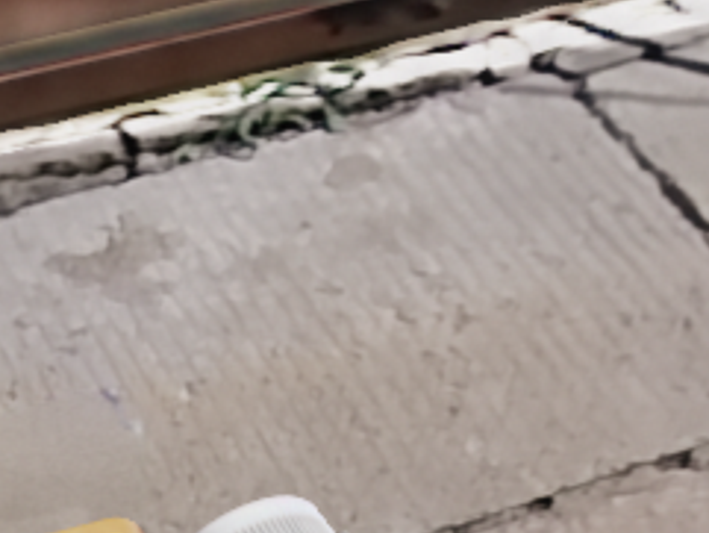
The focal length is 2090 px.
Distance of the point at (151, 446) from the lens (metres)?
Its depth is about 2.05 m.
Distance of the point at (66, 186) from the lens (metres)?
Its depth is about 2.31 m.
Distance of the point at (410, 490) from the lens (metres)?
Its depth is about 2.04 m.
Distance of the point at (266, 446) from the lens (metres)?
Its depth is about 2.06 m.
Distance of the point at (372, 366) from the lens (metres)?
Its depth is about 2.16 m.
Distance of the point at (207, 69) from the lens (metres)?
Its depth is about 2.40 m.
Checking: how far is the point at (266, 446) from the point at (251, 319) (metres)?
Around 0.18 m, point to point.
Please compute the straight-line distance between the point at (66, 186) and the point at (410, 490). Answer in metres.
0.55 m
